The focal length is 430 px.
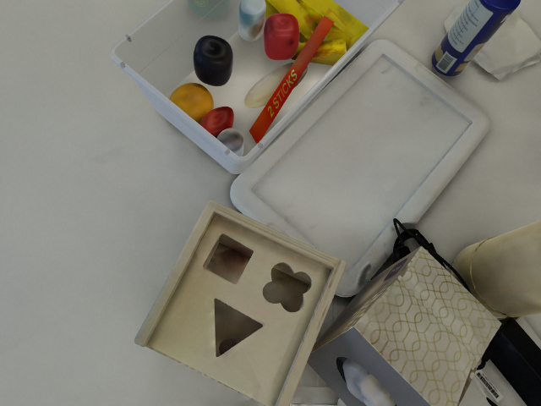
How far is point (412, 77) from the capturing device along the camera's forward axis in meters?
0.612

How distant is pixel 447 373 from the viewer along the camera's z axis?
371mm

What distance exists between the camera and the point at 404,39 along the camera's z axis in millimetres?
643

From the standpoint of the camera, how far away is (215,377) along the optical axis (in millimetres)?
363

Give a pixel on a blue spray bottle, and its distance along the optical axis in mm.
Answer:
(483, 19), 519 mm

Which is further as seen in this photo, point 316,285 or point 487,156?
point 487,156

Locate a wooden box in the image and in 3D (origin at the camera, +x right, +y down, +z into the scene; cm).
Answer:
[259,294], at (-1.0, 8.2, 38.6)

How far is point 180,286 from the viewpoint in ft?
1.256

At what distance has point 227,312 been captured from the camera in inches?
19.60

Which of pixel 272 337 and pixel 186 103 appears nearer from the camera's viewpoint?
pixel 272 337

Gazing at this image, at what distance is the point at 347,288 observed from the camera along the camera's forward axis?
0.512m

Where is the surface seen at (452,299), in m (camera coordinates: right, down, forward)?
(0.177, 0.094, 0.416)

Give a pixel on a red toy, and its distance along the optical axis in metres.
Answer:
(278, 33), 0.560 metres

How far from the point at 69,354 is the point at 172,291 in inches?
7.84

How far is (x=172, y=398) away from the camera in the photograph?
47.4cm

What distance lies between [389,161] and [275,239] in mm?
254

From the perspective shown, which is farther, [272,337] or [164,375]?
[164,375]

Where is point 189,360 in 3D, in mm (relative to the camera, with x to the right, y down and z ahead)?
(-69, 134, 365)

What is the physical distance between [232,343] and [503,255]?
0.948 feet

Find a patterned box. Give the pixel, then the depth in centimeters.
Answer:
(436, 320), 39.6 centimeters

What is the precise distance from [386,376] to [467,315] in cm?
10.8
